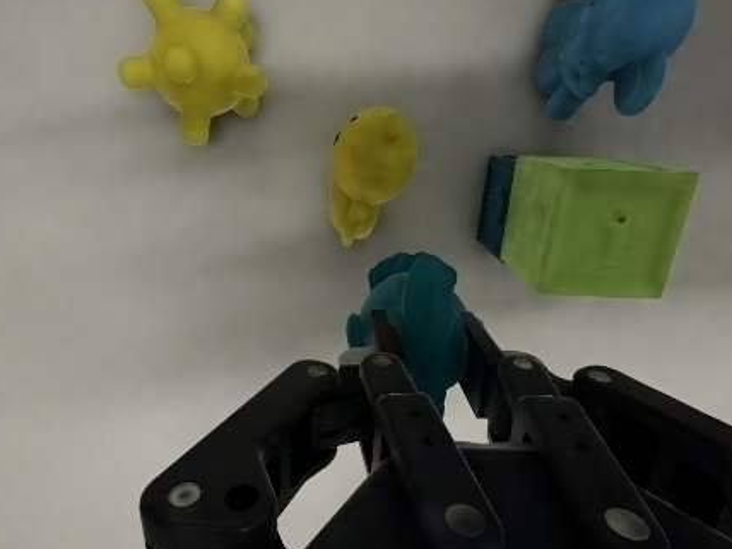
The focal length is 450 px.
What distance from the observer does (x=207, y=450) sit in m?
0.085

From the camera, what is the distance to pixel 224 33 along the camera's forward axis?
0.219m

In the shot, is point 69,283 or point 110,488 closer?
point 69,283

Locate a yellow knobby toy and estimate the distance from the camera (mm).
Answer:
(211, 60), 216 mm

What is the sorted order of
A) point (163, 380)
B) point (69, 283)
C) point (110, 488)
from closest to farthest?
point (69, 283)
point (163, 380)
point (110, 488)

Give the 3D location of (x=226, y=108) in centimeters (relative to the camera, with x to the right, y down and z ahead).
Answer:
(-7.5, -8.8, 24.0)

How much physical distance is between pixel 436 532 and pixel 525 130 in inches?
10.47

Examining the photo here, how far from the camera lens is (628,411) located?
0.113 m

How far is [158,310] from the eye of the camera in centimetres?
30.8

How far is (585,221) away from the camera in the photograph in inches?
7.69

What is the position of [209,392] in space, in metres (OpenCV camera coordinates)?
(-0.120, 0.090, 0.332)

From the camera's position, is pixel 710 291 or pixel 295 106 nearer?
pixel 295 106

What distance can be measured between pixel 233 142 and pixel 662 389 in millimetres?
355

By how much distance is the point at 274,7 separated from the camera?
25.5 centimetres

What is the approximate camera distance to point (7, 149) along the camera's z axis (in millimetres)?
268

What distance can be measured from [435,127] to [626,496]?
240 mm

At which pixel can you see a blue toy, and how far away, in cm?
[602,35], 20.1 cm

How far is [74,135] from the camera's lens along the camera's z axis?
26.8cm

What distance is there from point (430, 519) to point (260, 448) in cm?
3.7

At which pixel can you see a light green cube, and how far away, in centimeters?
(584,219), 19.5 centimeters
